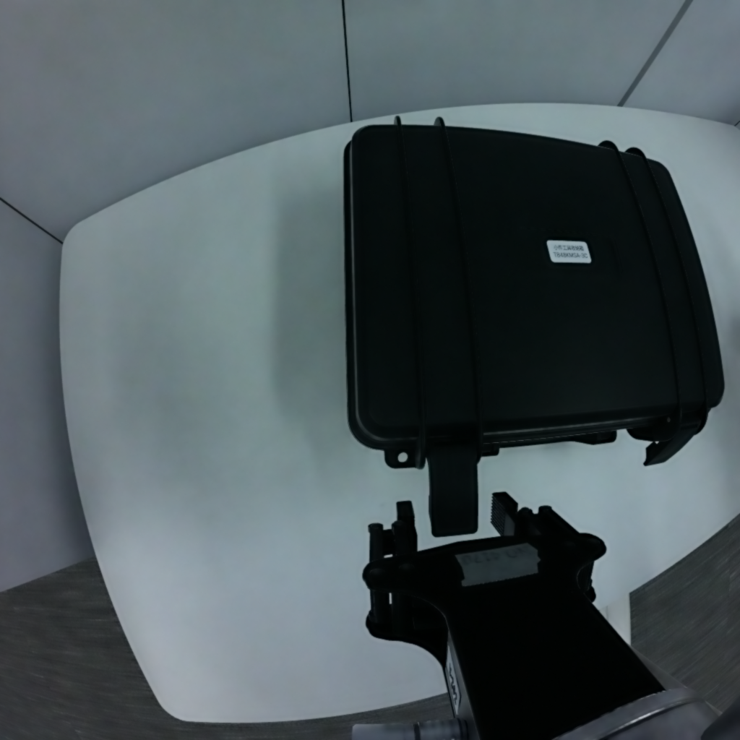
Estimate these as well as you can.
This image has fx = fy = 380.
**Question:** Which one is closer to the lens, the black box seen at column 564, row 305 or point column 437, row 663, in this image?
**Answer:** It's the black box seen at column 564, row 305.

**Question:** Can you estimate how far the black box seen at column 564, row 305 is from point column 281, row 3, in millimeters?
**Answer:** 326 mm

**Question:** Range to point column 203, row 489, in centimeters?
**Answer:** It's 30.7 cm away.

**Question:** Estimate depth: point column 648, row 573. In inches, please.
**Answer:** Roughly 11.3 in from the viewpoint.

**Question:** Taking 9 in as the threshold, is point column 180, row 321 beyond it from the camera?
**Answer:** yes

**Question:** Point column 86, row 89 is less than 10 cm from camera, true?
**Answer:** no

